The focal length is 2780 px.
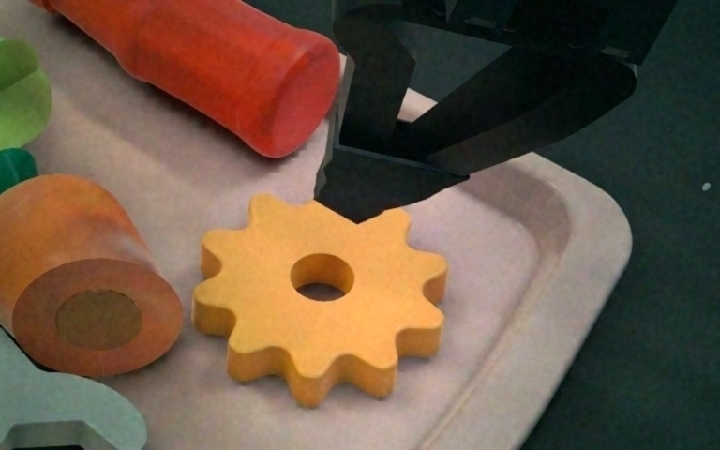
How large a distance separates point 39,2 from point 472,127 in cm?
16.6

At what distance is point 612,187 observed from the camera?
62.3 centimetres

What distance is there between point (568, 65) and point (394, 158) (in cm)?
4.3

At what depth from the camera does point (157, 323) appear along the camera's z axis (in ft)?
1.852

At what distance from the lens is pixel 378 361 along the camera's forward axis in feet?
1.856

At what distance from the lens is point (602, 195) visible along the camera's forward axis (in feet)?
1.980

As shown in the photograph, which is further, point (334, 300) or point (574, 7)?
point (334, 300)

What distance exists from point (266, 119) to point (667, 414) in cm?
10.7

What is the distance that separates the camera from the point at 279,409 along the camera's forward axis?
56.9cm

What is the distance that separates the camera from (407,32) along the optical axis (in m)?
0.476

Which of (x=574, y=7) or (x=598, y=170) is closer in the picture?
(x=574, y=7)

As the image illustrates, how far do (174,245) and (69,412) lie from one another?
63 millimetres

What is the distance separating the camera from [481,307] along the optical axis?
592 mm

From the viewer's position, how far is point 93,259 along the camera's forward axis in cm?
55.0

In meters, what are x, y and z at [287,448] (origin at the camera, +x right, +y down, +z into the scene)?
(-0.015, 0.045, 0.562)

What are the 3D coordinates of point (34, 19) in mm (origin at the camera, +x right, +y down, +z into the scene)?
(-75, -48, 642)

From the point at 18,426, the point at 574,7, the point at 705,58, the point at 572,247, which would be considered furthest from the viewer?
the point at 705,58
